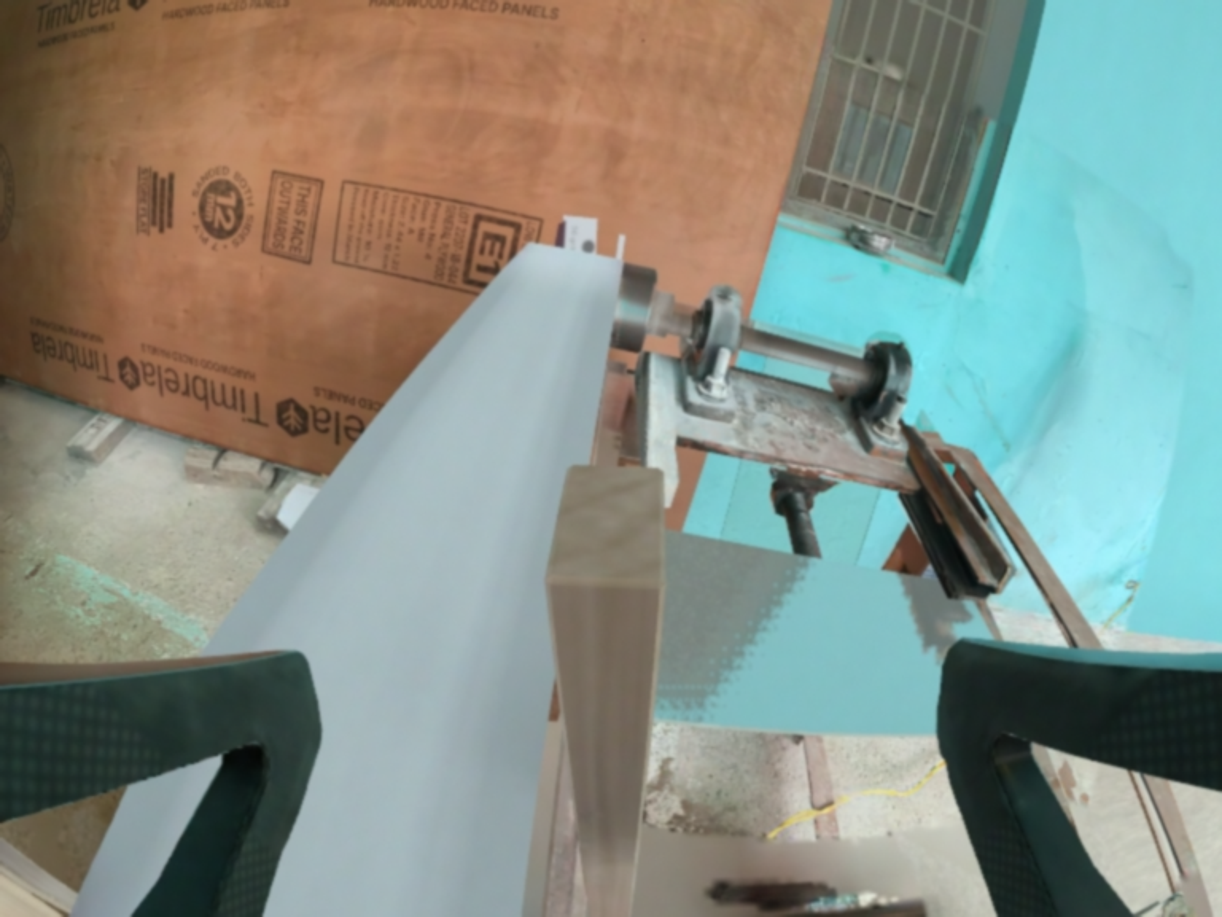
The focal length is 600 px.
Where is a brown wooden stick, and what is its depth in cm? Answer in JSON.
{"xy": [594, 567], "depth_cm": 9.9}
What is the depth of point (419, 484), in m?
0.234
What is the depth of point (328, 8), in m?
0.886
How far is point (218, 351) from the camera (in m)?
1.275
